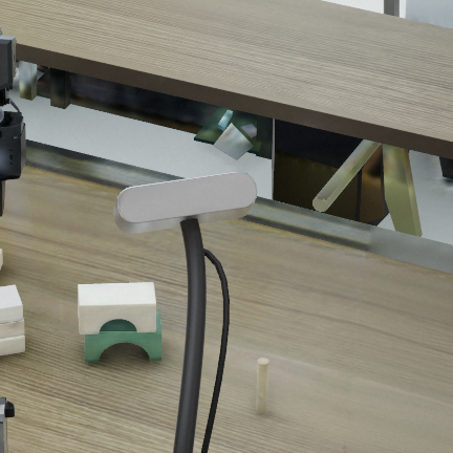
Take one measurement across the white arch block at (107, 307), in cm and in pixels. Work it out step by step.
True size ≈ 6.2 cm
Edge pixels: (77, 309), (156, 306)
Apparent size = √((156 - 77)² + (309 - 306)²) = 79 px
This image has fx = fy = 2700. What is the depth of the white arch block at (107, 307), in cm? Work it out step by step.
Depth = focal length · true size / apparent size = 2700 · 6.2 / 79 = 211.9 cm
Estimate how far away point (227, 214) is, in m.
1.71
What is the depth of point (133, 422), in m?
2.09
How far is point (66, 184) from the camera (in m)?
2.38
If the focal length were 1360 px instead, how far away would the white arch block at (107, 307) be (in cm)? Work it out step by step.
Depth = focal length · true size / apparent size = 1360 · 6.2 / 79 = 106.7 cm
